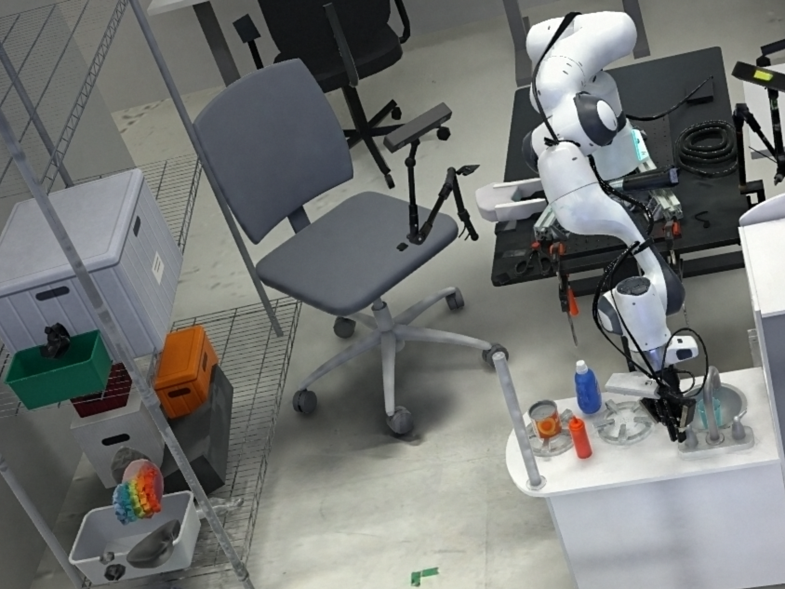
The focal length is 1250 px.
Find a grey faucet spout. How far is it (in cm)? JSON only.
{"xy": [708, 402], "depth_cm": 254.3}
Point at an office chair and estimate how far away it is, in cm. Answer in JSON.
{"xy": [263, 147], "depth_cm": 363.6}
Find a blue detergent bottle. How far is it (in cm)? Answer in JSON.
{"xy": [586, 401], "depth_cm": 277.0}
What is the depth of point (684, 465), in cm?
260.0
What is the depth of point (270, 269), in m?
3.65
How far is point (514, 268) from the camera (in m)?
2.87
